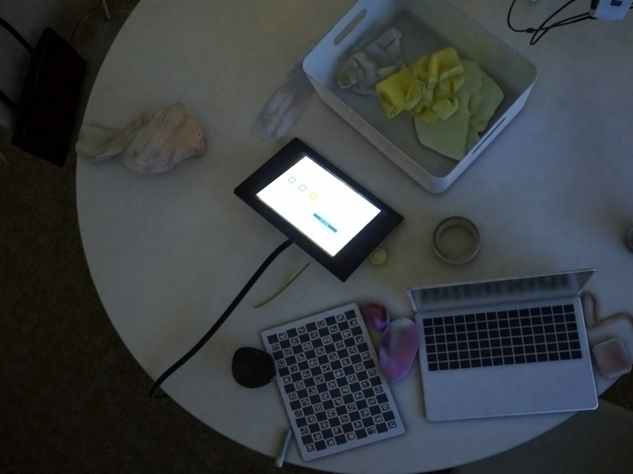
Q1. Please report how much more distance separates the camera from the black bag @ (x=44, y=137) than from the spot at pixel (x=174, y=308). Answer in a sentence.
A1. It's 33 centimeters farther away.

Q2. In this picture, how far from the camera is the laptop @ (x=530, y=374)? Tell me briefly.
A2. Roughly 135 centimeters.

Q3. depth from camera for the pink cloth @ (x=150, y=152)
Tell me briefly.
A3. 153 centimeters.

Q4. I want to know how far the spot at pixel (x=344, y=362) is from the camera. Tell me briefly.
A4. Around 143 centimeters.

